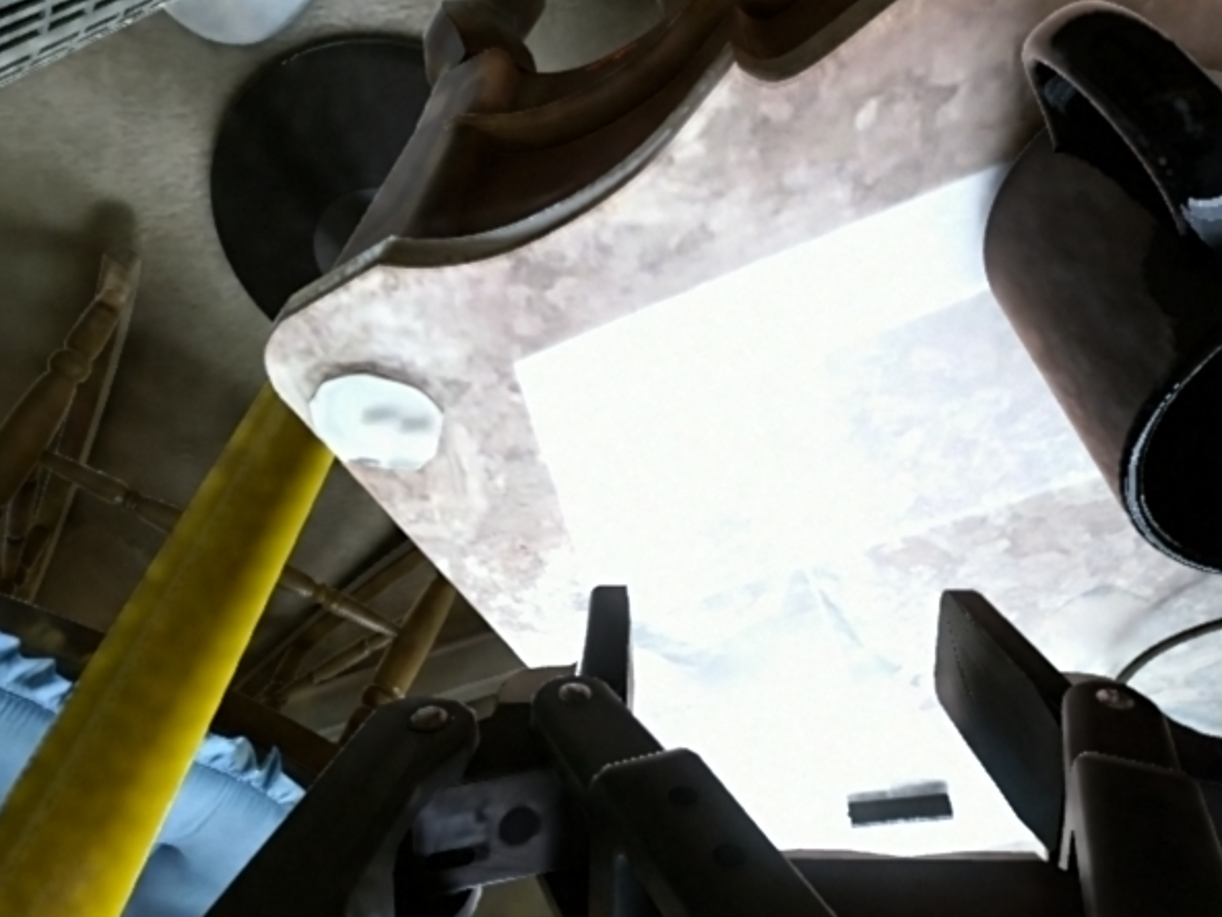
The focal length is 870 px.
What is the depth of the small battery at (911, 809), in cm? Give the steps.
Physical span ≈ 5.1 cm
Endpoints: (846, 815), (953, 806)
Apparent span = sqrt((953 - 846)^2 + (815 - 806)^2) = 107 px
Depth = focal length * physical span / apparent span = 870 * 5.1 / 107 = 41.5 cm
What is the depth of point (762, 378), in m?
0.279
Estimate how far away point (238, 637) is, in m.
0.451
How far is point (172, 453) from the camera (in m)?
1.037
